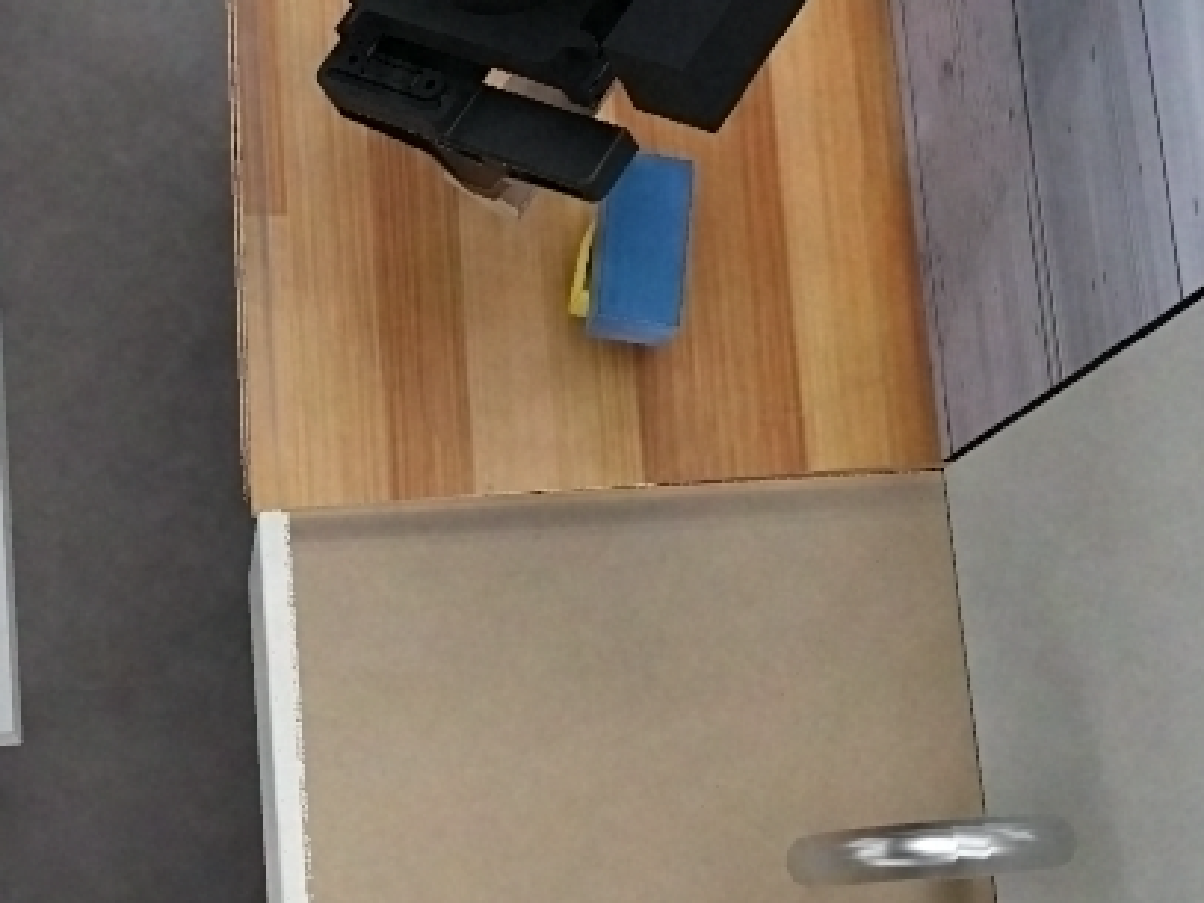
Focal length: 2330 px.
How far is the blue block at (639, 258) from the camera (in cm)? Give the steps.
Actual size ≈ 6.3 cm
Opposite edges: (631, 342), (649, 154)
Size in pixels = √((649 − 631)² + (342 − 154)²) = 189 px
Depth = focal length × actual size / size in pixels = 2330 × 6.3 / 189 = 77.7 cm
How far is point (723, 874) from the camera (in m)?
0.779
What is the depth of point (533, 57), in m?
0.615
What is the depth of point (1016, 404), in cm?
74.4
